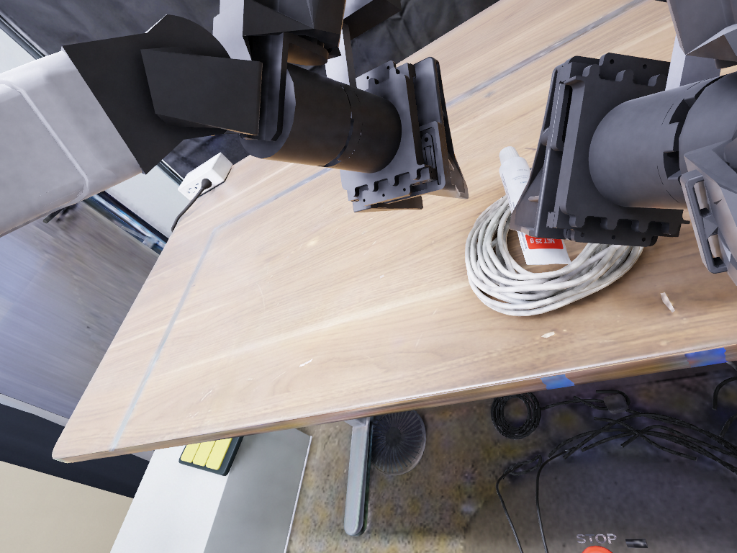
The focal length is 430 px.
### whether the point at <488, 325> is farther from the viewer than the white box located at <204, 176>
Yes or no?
No

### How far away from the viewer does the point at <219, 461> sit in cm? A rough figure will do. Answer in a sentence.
It's roughly 130cm from the lens.

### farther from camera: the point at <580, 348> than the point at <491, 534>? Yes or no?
No

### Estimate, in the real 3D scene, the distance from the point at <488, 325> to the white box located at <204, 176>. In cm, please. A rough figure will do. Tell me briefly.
91cm

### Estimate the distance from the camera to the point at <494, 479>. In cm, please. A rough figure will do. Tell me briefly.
Roughly 115cm.

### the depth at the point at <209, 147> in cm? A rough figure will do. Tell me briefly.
Approximately 119cm.

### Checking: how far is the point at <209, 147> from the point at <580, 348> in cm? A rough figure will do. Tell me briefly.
approx 113cm

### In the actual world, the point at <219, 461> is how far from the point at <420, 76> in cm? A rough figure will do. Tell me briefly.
Just about 130cm.

